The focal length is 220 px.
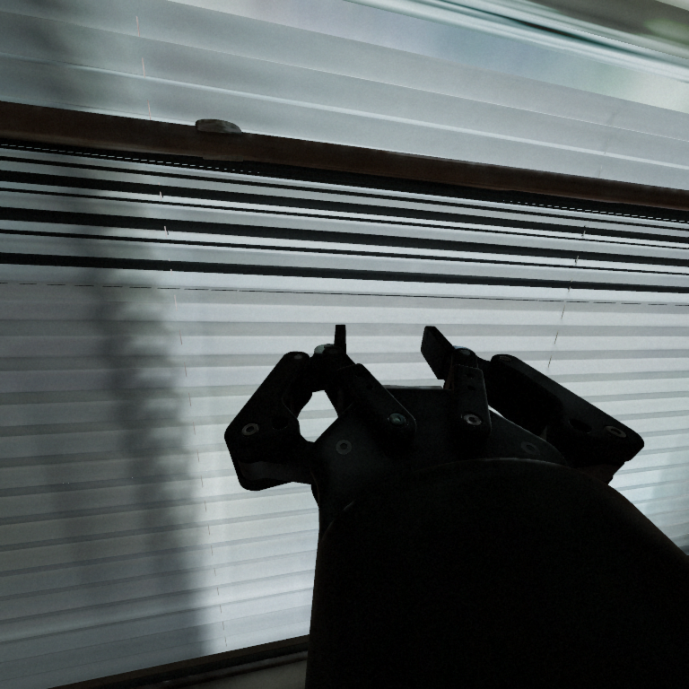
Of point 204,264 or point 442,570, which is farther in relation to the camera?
point 204,264

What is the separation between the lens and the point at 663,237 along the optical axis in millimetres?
280

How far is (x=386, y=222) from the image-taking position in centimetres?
22.3

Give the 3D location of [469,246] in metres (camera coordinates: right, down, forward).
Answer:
(0.136, -0.107, 0.243)

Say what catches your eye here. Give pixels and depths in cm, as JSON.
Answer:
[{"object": "window blind", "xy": [660, 202], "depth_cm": 25.6}]

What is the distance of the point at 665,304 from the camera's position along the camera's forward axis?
0.999 ft

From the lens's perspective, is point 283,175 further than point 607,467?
Yes

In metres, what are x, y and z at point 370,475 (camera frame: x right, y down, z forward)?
(0.008, 0.037, 0.064)

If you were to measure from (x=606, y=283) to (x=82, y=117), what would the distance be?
1.807 ft

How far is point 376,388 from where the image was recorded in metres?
0.088

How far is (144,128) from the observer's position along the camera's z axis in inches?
6.79

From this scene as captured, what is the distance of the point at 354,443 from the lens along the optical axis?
0.073 meters

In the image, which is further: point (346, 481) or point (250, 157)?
point (250, 157)

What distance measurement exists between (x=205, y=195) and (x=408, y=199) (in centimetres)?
18.7

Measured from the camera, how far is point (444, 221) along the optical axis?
9.47 inches

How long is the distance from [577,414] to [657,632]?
81mm

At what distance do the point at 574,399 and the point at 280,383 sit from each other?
0.120 meters

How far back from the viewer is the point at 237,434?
0.239 ft
